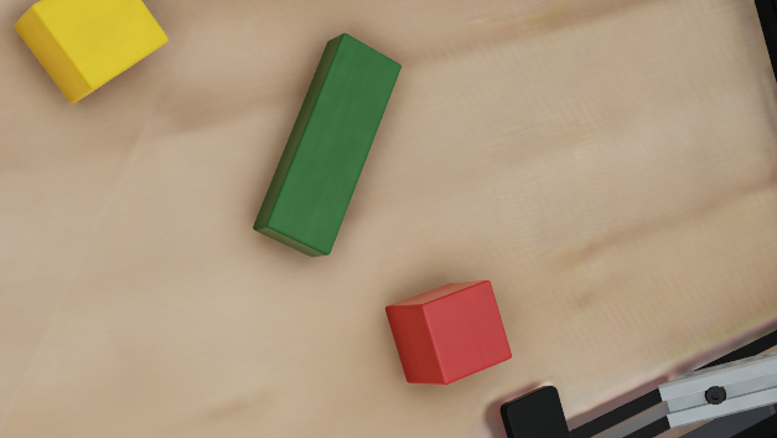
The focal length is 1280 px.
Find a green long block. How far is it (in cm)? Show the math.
Pixel: (315, 209)
Edge pixels: (288, 246), (369, 46)
Size in the image = sqrt((369 - 288)**2 + (246 - 46)**2) = 216 px
Real size ~ 7.8 cm
Distance from the camera = focal length * real size / size in the image = 1280 * 7.8 / 216 = 46.2 cm
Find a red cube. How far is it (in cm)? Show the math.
Pixel: (436, 345)
Edge pixels: (396, 349), (501, 317)
Size in the image = sqrt((501 - 396)**2 + (349 - 317)**2) = 110 px
Real size ~ 4.1 cm
Distance from the camera = focal length * real size / size in the image = 1280 * 4.1 / 110 = 47.7 cm
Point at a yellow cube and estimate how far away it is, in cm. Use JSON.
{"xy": [92, 5], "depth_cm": 39.1}
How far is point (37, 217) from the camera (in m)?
0.407
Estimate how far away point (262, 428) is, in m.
0.444
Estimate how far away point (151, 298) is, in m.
0.425
